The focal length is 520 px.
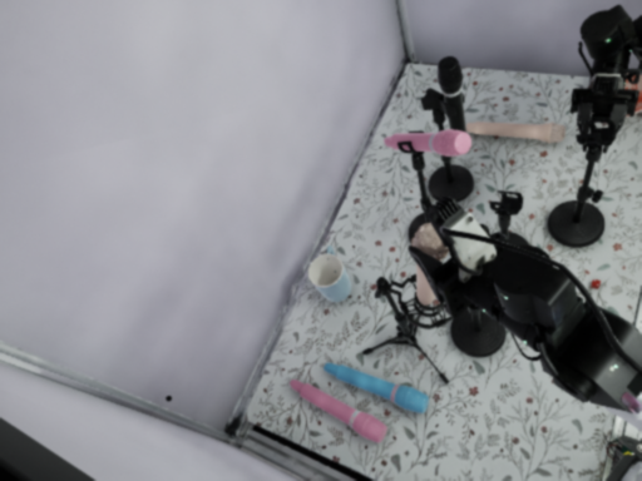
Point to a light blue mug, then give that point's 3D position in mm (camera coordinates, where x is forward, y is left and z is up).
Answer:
(331, 269), at (1240, -25, -70)

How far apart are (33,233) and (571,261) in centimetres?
101.9

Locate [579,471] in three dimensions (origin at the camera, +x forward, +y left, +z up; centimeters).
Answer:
(93.4, -46.5, -41.5)

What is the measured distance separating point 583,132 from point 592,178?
1.167 feet

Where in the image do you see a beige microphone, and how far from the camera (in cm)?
[508,127], 129.8 cm

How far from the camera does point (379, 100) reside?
4.961ft

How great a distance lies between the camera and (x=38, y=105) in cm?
63.5

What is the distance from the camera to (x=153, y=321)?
0.903m

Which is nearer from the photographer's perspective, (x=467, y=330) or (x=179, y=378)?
(x=179, y=378)

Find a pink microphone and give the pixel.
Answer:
(419, 140)

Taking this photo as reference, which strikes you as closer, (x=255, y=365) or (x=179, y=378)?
(x=179, y=378)

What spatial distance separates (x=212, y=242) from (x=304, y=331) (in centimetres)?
36.1

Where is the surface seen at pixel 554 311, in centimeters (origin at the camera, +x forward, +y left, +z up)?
(48.0, -21.6, -6.5)

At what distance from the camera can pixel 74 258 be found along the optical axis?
73.3 cm

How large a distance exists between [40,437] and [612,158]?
1262 mm

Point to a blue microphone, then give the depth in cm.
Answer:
(391, 392), 106.3 cm

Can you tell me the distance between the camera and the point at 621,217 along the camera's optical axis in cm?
113.8

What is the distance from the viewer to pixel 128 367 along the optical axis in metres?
0.876

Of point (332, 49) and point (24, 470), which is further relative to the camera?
point (332, 49)

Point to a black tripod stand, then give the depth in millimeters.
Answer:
(401, 318), 1004 millimeters

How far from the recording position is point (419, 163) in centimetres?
101.5

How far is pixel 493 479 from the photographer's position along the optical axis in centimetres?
96.9
